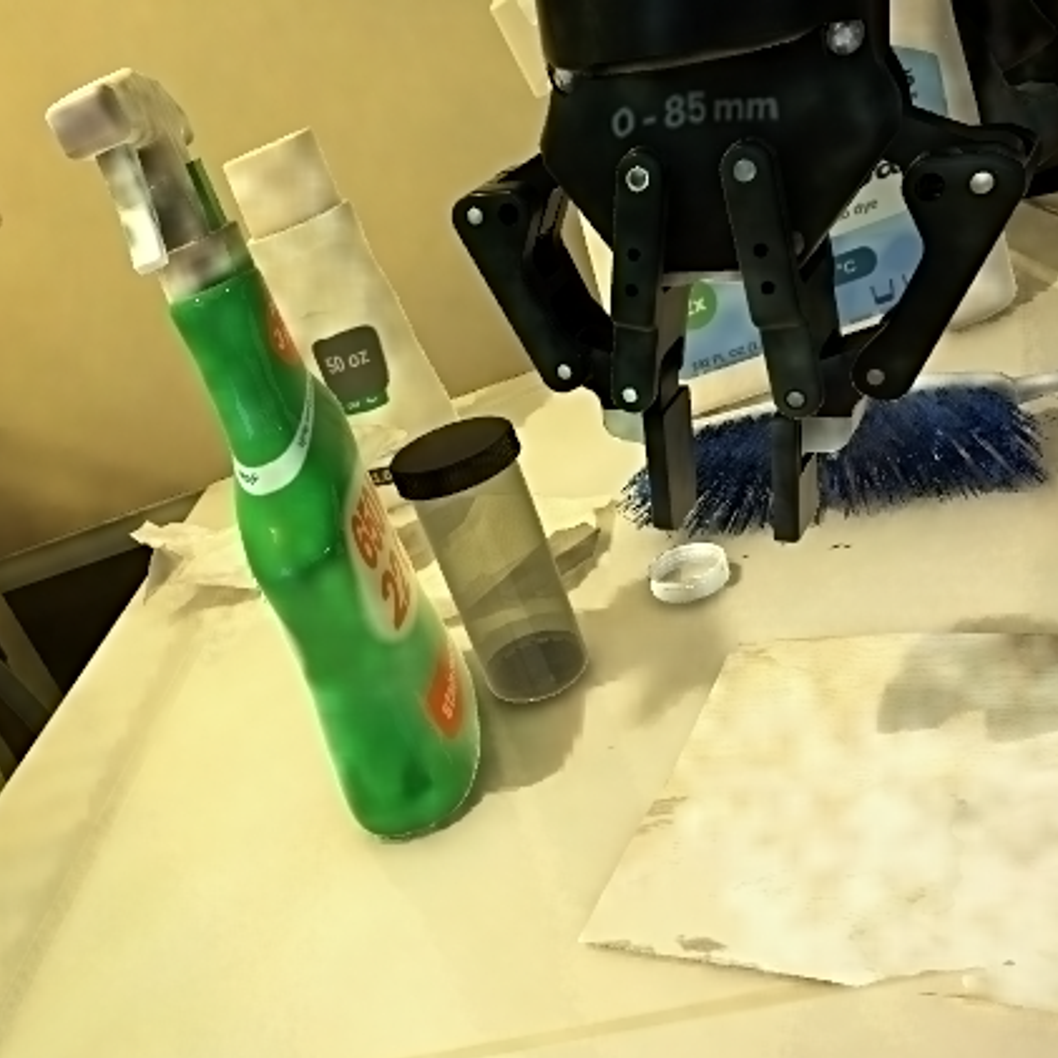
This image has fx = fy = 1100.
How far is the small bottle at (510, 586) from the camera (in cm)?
42.8
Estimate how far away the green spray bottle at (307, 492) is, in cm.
37.6
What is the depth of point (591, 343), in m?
0.303
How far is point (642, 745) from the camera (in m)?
0.395
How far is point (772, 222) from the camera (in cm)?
24.9
